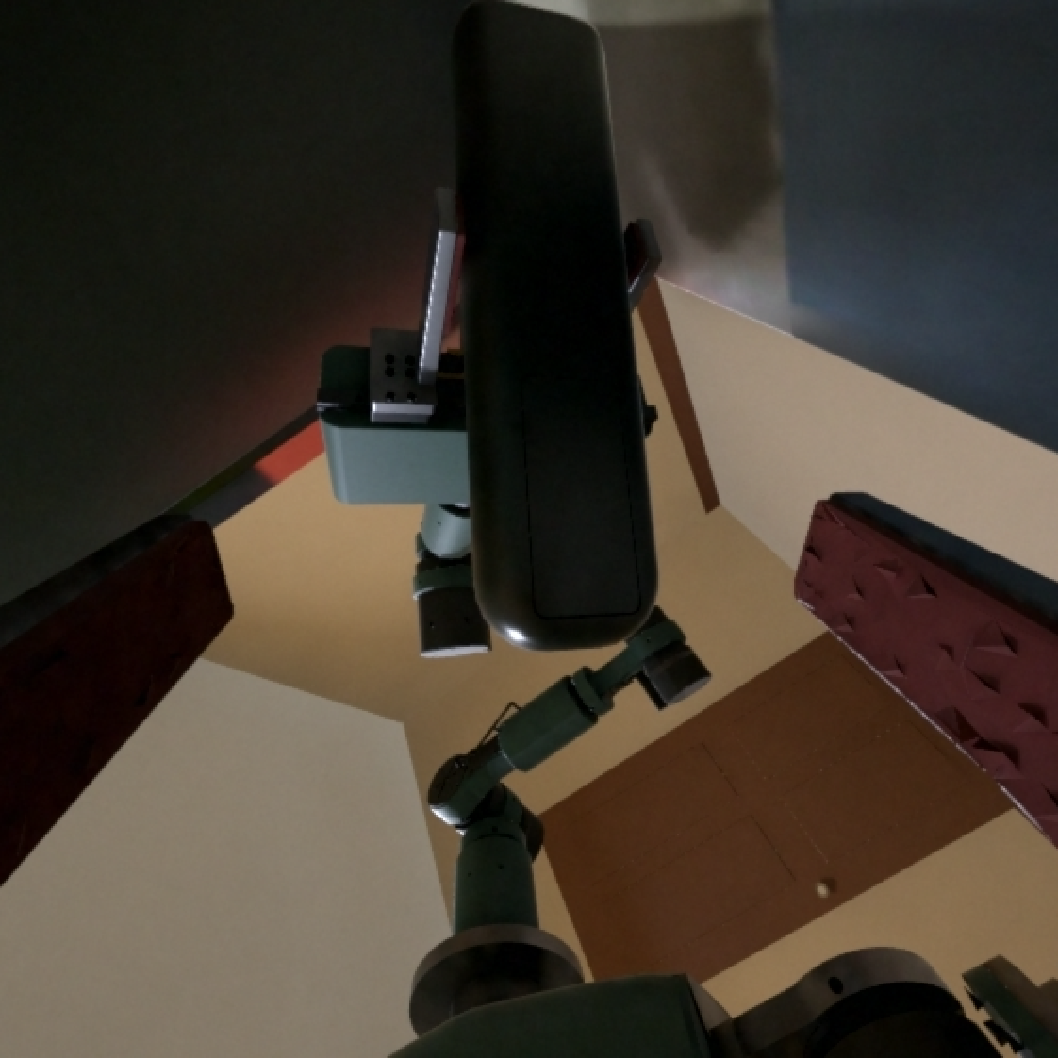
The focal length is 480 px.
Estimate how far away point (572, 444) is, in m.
0.125
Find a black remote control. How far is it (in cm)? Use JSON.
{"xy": [517, 82], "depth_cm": 14.7}
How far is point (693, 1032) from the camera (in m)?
0.291
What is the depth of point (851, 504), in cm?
6.6
